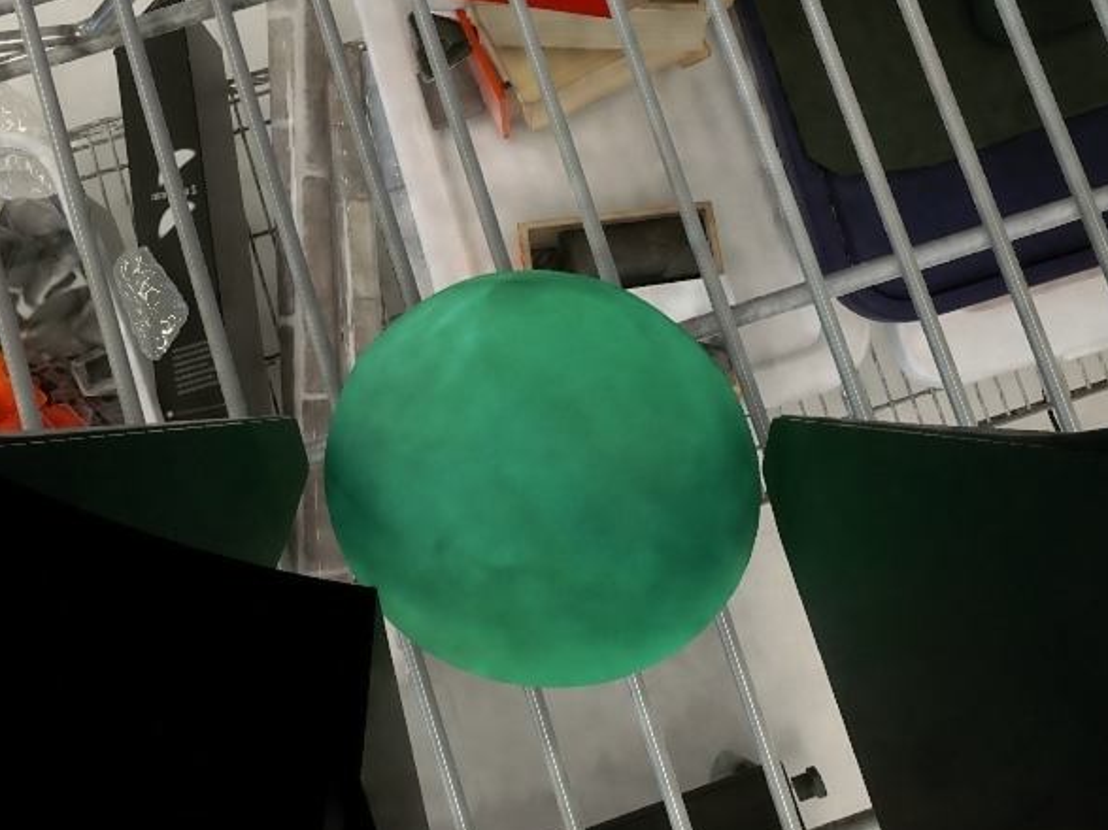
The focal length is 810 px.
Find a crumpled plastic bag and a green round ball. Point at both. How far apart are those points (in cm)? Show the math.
Crumpled plastic bag: at (151, 282), depth: about 61.4 cm
Green round ball: at (486, 508), depth: about 10.3 cm
Offset across the image: about 30.0 cm
Depth offset = 61.4 - 10.3 = 51.1 cm
Straight-line distance = sqrt(offset across the image^2 + depth offset^2) = sqrt(30.0^2 + 51.1^2) = 59.3 cm
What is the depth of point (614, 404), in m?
0.11
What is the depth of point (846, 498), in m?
0.09
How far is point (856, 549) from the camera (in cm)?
9.2
